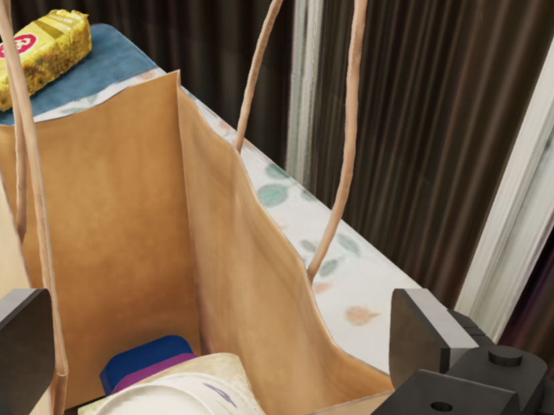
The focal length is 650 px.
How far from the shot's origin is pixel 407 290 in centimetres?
14.0

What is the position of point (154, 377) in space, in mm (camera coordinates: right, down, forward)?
(-63, 88, 333)

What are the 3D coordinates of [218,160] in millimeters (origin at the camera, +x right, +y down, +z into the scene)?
(-26, -21, 295)

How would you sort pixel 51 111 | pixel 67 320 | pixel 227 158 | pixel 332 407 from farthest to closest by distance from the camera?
pixel 51 111, pixel 67 320, pixel 227 158, pixel 332 407

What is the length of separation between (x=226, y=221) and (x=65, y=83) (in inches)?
21.29

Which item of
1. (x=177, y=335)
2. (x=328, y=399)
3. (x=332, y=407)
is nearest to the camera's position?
(x=332, y=407)

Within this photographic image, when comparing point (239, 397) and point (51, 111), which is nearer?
point (239, 397)

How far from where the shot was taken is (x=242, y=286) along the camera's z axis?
0.308 metres

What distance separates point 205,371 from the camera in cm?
33.2

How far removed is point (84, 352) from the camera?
1.388 ft

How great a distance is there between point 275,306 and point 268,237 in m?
0.033

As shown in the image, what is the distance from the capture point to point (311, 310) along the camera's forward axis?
0.223 m

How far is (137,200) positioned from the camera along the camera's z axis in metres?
0.365

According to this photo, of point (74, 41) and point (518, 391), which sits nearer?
point (518, 391)

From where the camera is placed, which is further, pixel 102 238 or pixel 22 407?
pixel 102 238

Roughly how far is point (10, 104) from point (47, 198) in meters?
0.450

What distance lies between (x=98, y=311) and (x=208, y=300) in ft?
0.239

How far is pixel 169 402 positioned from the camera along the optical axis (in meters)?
0.221

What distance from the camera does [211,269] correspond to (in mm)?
355

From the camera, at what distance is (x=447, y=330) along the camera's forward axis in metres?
0.116

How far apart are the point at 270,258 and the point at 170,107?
0.119m

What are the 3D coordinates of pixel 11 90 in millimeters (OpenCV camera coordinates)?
(-93, -41, 228)
